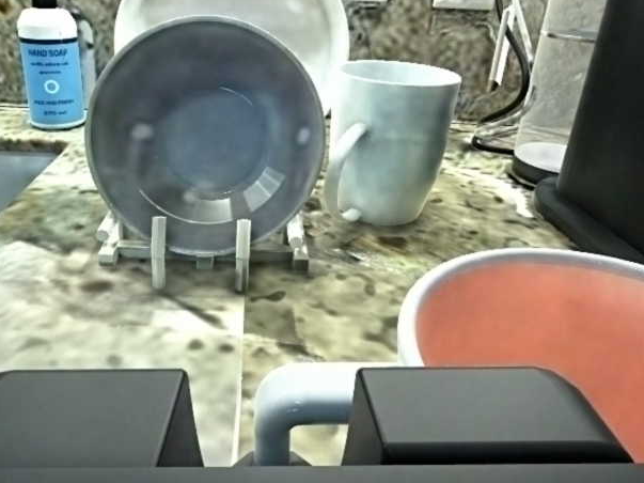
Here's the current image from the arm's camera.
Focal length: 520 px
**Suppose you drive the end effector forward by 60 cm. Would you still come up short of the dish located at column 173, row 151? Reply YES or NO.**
NO

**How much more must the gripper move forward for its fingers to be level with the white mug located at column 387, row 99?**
0.239 m

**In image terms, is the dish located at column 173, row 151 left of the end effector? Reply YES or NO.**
YES

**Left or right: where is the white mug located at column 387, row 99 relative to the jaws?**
right

